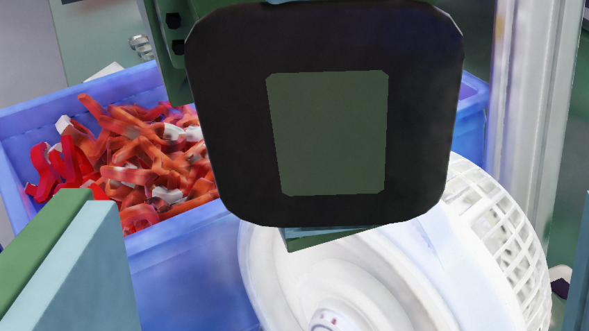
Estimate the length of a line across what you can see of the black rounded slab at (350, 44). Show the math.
Actual span ≈ 3.2 cm
Edge pixels: (218, 7), (461, 76)
Apparent span = √((461 - 218)² + (76 - 7)²) = 253 px
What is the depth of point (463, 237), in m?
0.393
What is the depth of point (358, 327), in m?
0.443
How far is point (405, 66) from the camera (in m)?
0.092
